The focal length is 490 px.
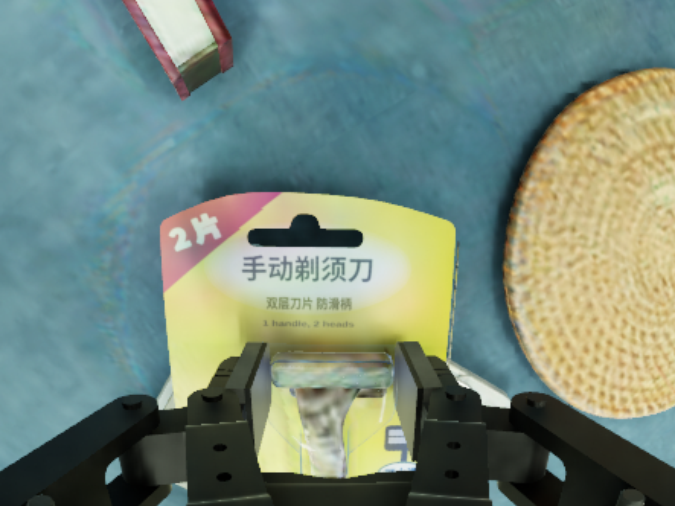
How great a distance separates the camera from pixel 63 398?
0.639 ft

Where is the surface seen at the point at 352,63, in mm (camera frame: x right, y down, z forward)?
(6, -70, 172)

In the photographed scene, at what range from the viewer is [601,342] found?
18.7cm

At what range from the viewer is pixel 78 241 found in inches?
7.17

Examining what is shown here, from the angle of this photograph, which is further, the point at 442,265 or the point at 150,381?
the point at 150,381

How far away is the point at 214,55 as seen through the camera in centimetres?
14.8

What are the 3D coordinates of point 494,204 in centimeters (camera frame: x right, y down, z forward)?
(6.0, -1.9, 18.3)

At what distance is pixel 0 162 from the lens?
17.5 cm

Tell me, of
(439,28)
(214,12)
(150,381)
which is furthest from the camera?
(150,381)

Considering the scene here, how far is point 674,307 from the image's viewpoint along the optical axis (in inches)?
7.30

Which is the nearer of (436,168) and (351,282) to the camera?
(351,282)

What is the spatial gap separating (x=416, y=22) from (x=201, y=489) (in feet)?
0.548

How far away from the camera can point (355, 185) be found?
0.180 meters

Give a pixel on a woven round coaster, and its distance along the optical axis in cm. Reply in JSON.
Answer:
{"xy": [608, 331], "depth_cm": 18.6}

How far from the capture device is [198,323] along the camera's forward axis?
15.6 cm

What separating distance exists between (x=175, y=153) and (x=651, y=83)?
19.3 cm

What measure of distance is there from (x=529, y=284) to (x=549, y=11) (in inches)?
4.32

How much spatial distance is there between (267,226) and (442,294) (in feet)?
0.195
